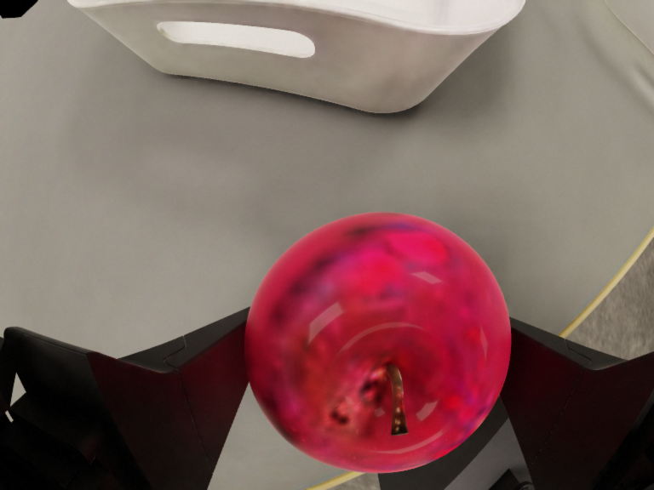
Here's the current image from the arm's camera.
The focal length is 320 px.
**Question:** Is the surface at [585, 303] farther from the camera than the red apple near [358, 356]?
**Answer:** Yes.

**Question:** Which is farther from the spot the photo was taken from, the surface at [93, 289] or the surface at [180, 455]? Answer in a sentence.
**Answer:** I think the surface at [93, 289].

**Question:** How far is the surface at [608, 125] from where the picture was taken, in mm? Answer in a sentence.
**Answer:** That's 156 millimetres.

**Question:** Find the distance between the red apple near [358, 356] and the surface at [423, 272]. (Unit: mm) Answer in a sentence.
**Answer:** I'd say 24 millimetres.

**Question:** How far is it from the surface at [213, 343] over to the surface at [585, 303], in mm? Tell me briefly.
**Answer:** About 219 millimetres.

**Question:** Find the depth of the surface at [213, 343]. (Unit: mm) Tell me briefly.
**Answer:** 71 millimetres from the camera.

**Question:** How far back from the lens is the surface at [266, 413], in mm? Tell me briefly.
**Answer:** Maybe 75 millimetres.

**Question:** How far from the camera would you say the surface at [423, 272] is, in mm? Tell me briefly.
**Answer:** Estimated at 67 millimetres.

